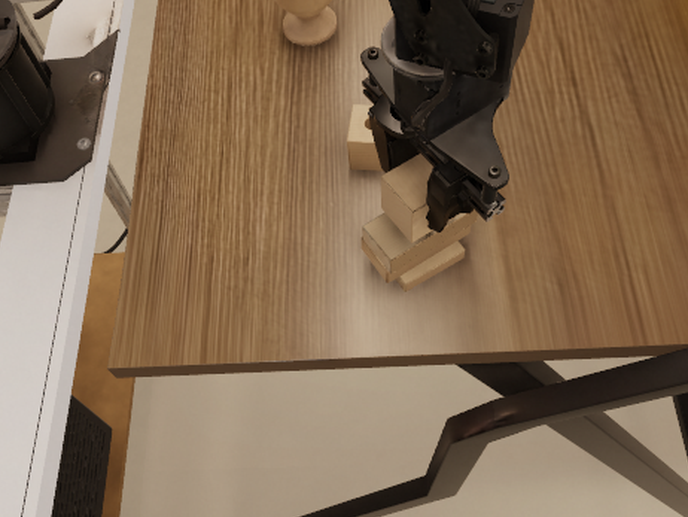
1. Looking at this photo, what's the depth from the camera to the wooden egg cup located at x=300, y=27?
53.9 centimetres.
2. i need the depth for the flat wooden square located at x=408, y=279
43.1 centimetres.
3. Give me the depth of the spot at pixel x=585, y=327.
42.0 centimetres.
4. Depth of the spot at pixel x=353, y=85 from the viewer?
52.0 centimetres.
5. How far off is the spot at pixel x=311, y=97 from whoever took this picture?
51.7 centimetres.
